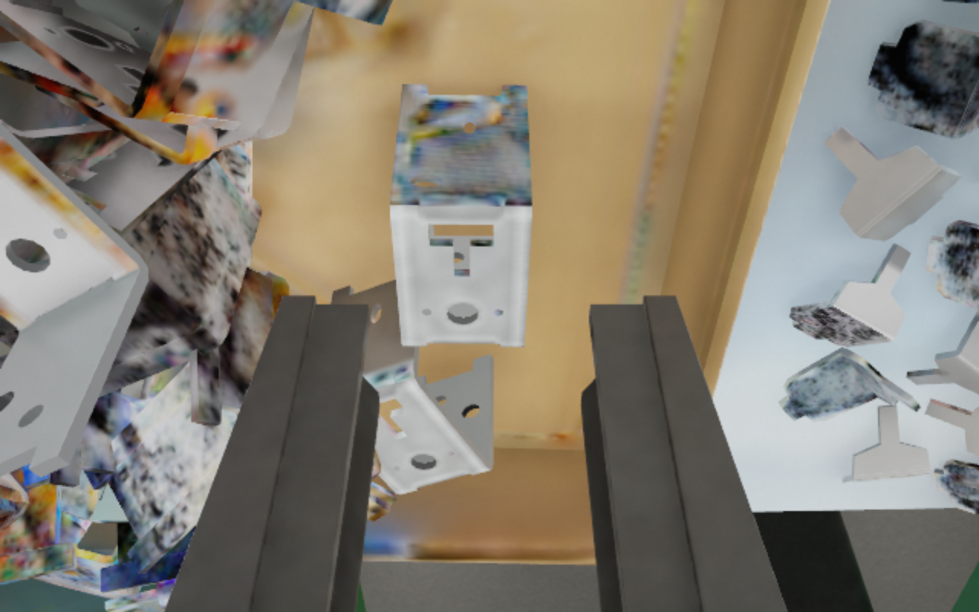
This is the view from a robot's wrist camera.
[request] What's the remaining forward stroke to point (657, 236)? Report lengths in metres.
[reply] about 0.051 m
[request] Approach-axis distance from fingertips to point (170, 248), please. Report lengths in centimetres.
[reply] about 0.8 cm
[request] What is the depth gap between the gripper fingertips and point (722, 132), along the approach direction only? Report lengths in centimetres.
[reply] about 3.5 cm
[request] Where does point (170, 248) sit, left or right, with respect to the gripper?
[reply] left
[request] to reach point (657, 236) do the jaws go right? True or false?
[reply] true
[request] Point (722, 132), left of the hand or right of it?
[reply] right
